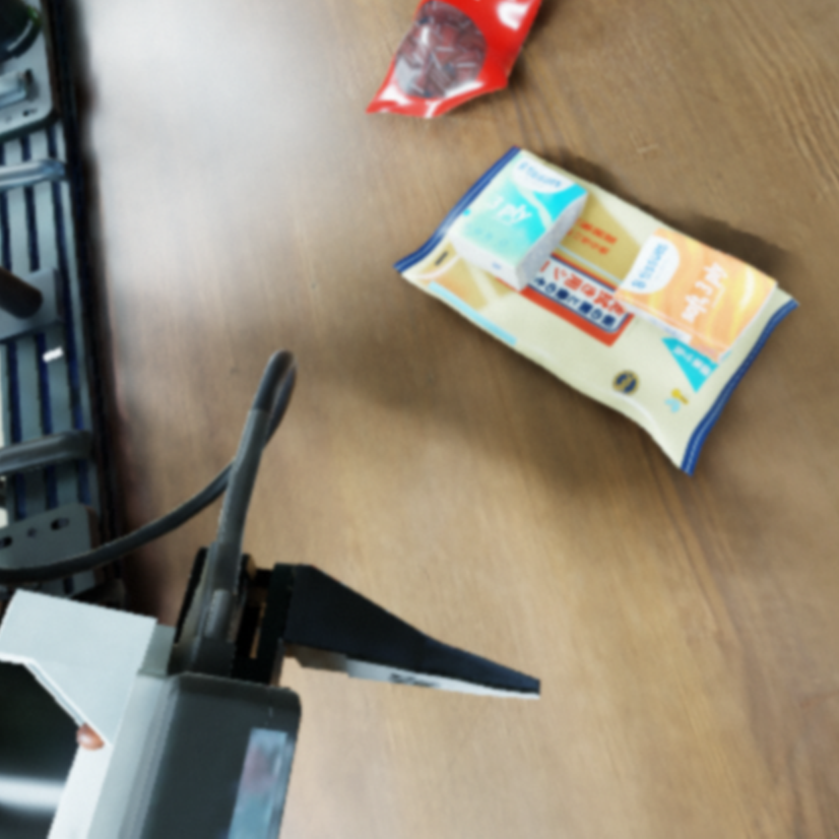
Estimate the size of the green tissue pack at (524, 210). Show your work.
Physical span ≈ 7.4 cm
Edge pixels: (481, 267), (554, 171)
Span in the image = √((554 − 481)² + (267 − 171)²) = 121 px
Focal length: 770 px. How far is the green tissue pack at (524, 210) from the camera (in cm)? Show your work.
Depth = focal length × physical span / span in the image = 770 × 7.4 / 121 = 47.1 cm
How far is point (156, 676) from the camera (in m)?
0.140
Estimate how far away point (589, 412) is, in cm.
46.6
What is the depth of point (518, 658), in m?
0.422
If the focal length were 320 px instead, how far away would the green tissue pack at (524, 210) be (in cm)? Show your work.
Depth = focal length × physical span / span in the image = 320 × 7.4 / 121 = 19.6 cm
